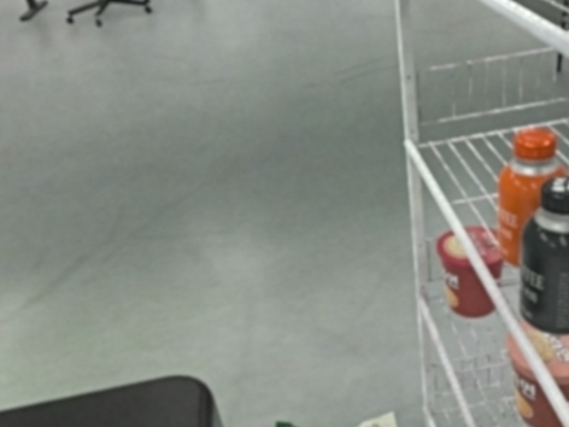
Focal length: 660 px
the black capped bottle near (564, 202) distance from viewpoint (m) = 0.48
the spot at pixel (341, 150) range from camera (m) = 2.33
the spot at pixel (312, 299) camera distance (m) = 1.61
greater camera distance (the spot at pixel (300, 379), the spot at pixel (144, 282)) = spot at pixel (144, 282)
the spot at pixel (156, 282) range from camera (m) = 1.81
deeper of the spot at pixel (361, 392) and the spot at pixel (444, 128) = spot at pixel (444, 128)
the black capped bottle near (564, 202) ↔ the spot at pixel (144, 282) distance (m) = 1.47
